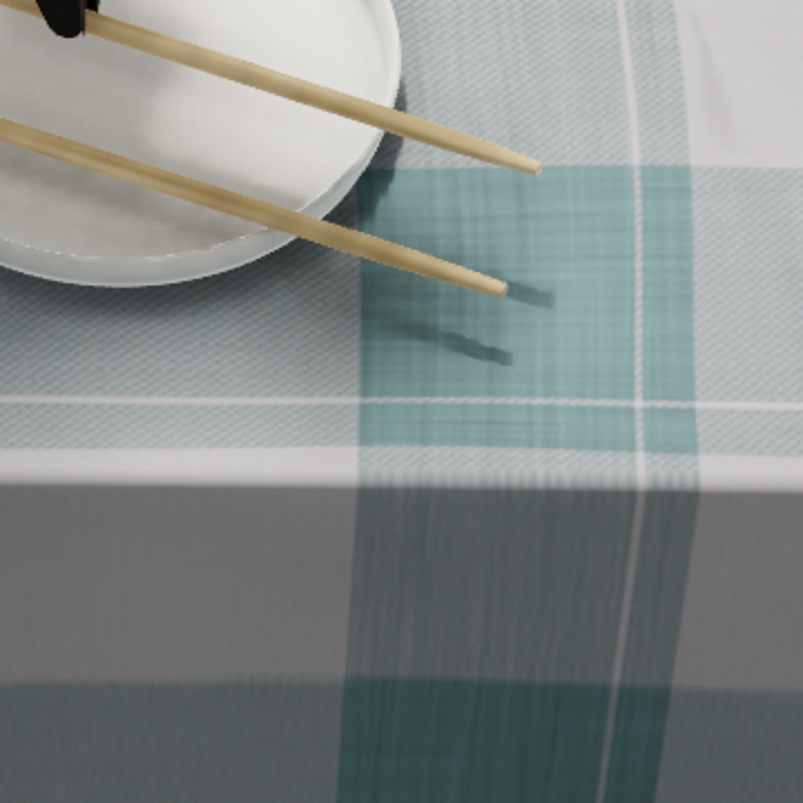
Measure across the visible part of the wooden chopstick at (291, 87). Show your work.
Actual size ≈ 10.4 cm
Opposite edges: (84, 20), (541, 169)
Size in pixels = sqrt((541 - 84)^2 + (169 - 20)^2) = 481 px
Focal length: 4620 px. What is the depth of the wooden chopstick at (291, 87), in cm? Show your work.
Depth = focal length * actual size / size in pixels = 4620 * 10.4 / 481 = 99.9 cm
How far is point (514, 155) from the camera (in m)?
0.97
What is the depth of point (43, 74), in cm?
101.9
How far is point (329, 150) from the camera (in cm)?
100.5
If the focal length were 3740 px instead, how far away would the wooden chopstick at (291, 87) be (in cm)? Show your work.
Depth = focal length * actual size / size in pixels = 3740 * 10.4 / 481 = 80.9 cm
